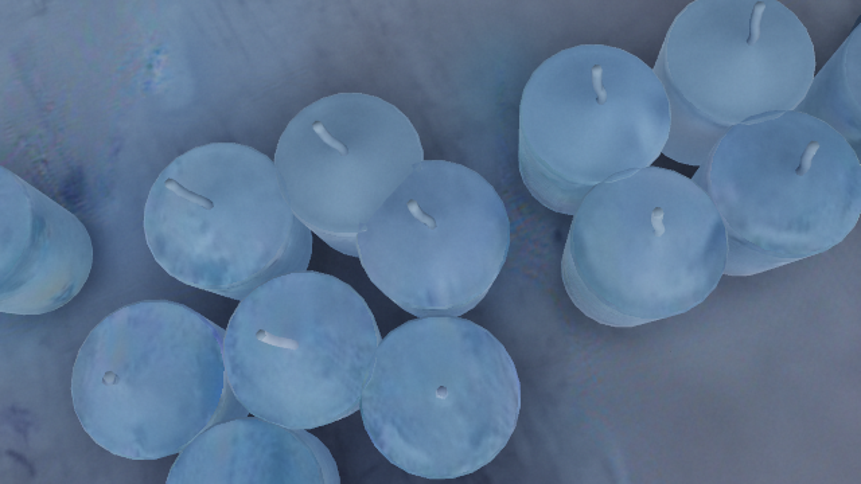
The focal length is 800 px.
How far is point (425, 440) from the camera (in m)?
0.182
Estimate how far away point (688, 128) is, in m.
0.212
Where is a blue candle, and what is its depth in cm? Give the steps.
Position in the image: (354, 163)
Edge pixels: (301, 221), (386, 102)
Size in the image = √((386 - 301)² + (221 - 102)²) = 146 px
Real size ≈ 3.8 cm
Distance from the camera = focal length × real size / size in the image = 800 × 3.8 / 146 = 20.8 cm
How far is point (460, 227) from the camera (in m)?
0.191
